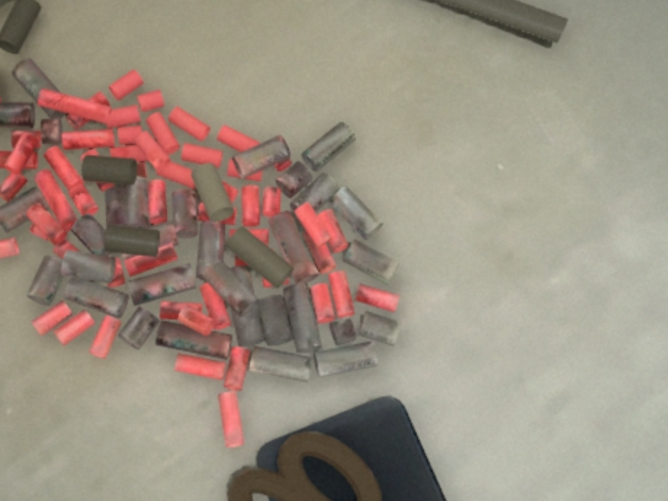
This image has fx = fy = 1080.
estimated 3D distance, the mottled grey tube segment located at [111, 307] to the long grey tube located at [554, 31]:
24.5 cm
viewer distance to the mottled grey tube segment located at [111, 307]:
46.4 cm
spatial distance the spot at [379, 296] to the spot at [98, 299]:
12.3 cm
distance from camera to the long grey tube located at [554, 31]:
51.7 cm
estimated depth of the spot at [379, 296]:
47.8 cm
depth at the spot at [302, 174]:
49.0 cm
